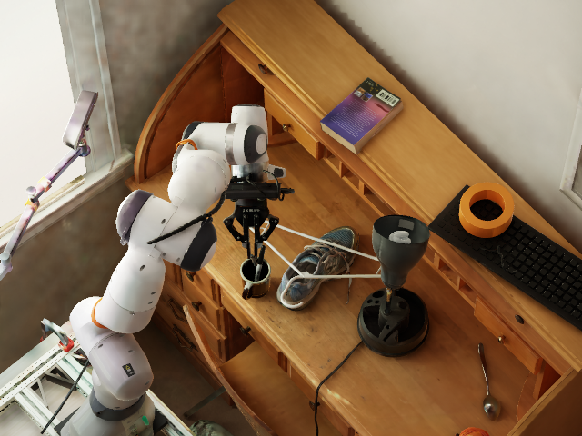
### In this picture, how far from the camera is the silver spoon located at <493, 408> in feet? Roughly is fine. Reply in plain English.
The image puts the silver spoon located at <493, 408> at a depth of 15 feet.

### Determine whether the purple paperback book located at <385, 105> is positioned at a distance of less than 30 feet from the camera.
Yes.

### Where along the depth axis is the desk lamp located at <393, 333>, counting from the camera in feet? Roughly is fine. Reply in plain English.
The distance between the lens and the desk lamp located at <393, 333> is 15 feet.

